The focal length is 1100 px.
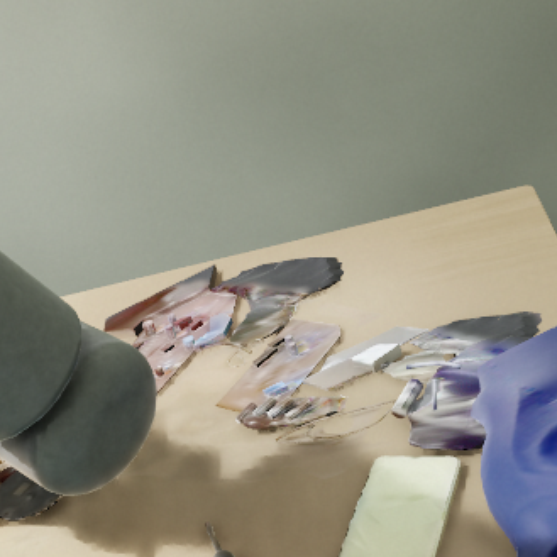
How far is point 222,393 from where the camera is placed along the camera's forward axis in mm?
1065

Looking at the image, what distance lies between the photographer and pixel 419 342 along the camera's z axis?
1032mm

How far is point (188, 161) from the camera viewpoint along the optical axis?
5.875 ft

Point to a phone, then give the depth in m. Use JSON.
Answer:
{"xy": [417, 522], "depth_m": 0.833}

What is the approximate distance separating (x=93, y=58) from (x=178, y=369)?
748 millimetres

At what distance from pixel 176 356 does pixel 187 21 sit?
718 mm

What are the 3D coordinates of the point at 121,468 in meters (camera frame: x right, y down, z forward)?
(-0.085, 0.102, 0.583)

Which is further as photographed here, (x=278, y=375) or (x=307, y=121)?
(x=307, y=121)

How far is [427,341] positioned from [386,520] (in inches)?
9.22

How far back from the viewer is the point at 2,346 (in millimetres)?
503

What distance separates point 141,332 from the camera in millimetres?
1198

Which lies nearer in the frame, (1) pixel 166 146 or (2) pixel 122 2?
(2) pixel 122 2

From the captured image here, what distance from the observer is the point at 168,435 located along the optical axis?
1028 mm

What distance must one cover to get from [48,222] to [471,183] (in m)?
0.708

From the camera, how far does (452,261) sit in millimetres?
1166

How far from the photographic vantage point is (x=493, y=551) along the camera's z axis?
0.802 meters

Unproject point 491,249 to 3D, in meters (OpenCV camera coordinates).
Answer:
(0.225, -0.030, 1.166)

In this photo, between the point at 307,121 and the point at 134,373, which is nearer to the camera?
the point at 134,373
